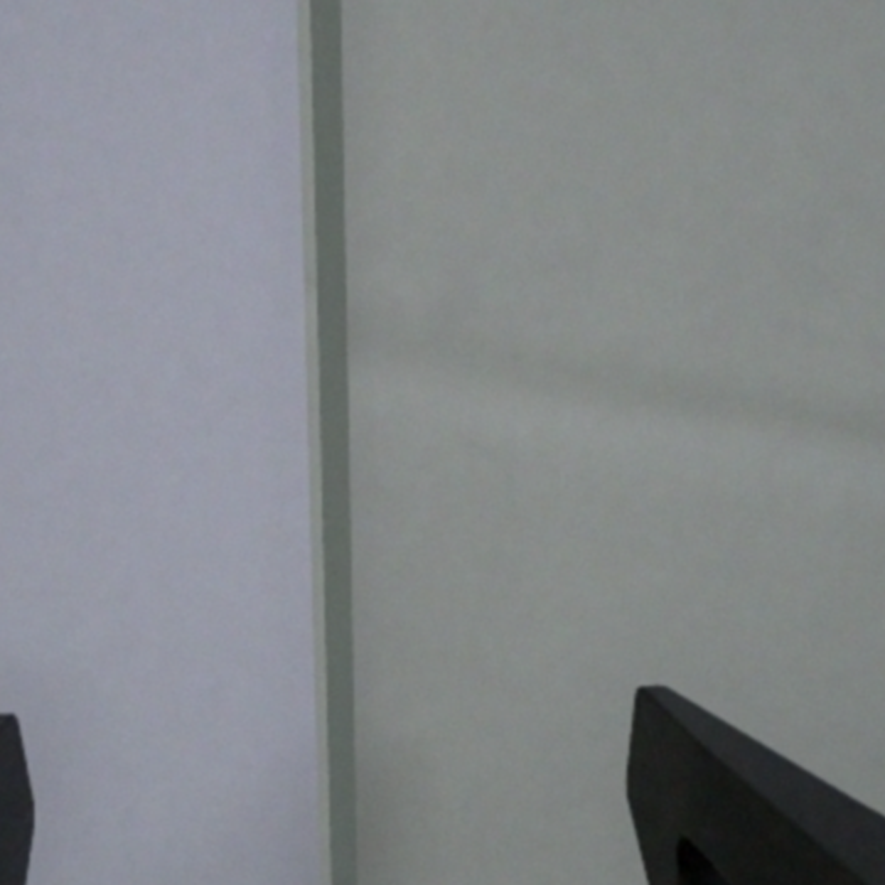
- Along the hand's own axes, what displacement gets it to point [161, 237] (inches)? Leave out the unit. Use signs: + is right and up and forward.
= -0.8, +1.6, +1.9
